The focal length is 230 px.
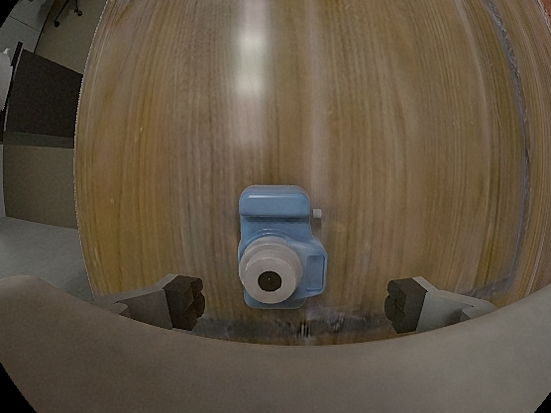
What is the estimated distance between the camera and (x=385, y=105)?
0.143m

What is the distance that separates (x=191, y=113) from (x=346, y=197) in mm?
126

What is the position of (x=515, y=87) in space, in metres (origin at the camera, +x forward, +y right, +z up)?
(0.130, 0.281, 0.135)

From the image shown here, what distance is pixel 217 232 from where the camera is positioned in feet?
0.526

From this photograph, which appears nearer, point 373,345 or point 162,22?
point 373,345

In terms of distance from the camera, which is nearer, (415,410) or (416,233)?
(415,410)

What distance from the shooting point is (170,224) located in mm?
160

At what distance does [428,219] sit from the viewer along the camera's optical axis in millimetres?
156

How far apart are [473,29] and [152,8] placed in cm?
33.2

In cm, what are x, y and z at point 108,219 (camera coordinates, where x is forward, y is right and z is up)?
(16.2, -14.5, -1.3)

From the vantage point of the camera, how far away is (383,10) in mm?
129

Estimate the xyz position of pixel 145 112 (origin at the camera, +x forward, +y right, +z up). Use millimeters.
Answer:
(148, -103, 72)

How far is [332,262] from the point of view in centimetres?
16.2

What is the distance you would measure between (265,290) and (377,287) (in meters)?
0.105

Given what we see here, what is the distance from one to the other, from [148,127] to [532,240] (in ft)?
1.471

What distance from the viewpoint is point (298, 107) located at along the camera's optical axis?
0.478 ft

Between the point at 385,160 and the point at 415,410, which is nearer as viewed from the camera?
the point at 415,410

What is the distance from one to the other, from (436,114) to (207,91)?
0.595 feet

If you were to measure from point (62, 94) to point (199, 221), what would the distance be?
431 mm

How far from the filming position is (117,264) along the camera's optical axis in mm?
168

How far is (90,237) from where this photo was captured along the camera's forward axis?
165 mm
